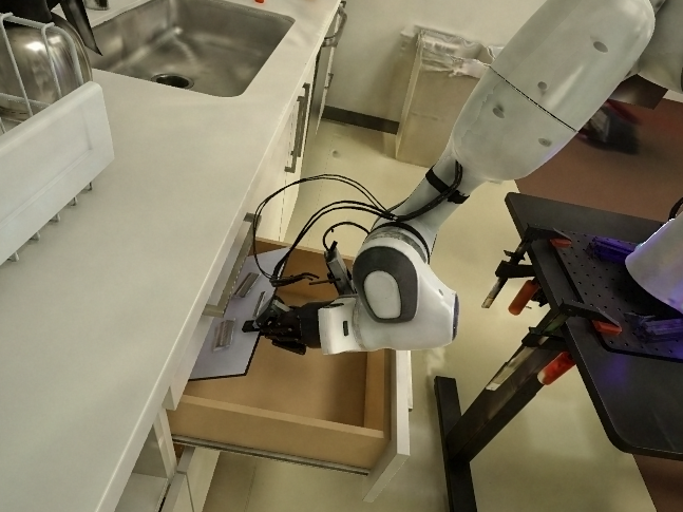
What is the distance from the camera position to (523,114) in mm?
378

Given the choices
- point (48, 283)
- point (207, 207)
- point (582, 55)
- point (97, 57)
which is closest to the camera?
point (582, 55)

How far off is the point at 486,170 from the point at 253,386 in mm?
591

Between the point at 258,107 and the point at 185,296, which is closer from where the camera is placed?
the point at 185,296

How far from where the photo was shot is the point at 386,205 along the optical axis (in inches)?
85.65

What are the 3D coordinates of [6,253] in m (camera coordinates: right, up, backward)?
(-0.324, 0.002, -0.393)

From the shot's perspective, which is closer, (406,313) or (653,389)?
(406,313)

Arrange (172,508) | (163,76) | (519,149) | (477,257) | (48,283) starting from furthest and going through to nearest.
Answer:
(477,257) > (163,76) > (172,508) > (48,283) > (519,149)

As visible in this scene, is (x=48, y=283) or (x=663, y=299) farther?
(x=663, y=299)

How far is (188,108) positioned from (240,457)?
2.977ft

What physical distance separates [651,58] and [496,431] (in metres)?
0.907

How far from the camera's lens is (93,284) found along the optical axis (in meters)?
0.436

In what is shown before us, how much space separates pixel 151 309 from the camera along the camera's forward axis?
1.400 feet

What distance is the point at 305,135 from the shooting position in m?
1.720

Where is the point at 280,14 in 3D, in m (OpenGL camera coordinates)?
(-0.203, 0.799, -1.364)

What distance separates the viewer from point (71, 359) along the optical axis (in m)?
0.371

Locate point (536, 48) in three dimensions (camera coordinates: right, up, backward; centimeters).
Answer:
(17.2, 18.3, -36.3)

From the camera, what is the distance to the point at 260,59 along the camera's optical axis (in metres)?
1.400

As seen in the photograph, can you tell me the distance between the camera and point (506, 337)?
1646 millimetres

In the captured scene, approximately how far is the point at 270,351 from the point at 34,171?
556 millimetres

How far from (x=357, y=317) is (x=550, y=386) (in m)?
1.261

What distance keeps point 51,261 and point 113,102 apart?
0.401 m

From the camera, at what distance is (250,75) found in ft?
4.222
